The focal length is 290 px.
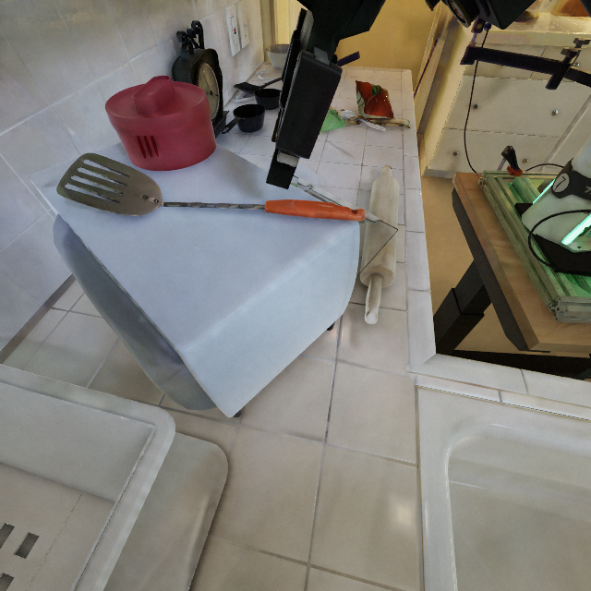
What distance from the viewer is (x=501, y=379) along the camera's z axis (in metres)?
0.406

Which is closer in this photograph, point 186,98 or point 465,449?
point 186,98

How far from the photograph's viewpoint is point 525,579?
0.426m

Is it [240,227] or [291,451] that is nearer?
[240,227]

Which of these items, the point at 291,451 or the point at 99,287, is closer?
the point at 99,287

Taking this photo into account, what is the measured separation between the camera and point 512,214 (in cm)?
72.4

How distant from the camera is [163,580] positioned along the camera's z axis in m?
0.282

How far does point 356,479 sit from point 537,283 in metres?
0.586

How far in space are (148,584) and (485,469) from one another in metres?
0.504

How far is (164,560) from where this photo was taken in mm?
291

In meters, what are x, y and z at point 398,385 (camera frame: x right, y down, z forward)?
(0.143, 0.125, 0.402)

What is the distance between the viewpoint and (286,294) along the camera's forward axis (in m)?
0.270

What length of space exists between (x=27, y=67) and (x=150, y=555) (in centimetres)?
63.3

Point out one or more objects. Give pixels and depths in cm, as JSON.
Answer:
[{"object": "wooden rolling pin", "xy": [374, 278], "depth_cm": 47.3}, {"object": "orange handled slotted spatula", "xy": [141, 203], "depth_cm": 31.1}, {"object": "red container", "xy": [169, 138], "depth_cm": 33.6}, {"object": "white mini oven", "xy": [231, 310], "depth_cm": 23.5}, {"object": "black cup", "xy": [251, 114], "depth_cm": 89.6}, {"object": "red snack bag", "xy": [368, 97], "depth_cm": 87.8}]

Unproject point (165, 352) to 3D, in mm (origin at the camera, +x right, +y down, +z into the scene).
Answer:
(-105, 46, 235)

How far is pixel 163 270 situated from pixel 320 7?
0.724ft

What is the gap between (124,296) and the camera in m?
0.270

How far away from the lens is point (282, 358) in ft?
1.150
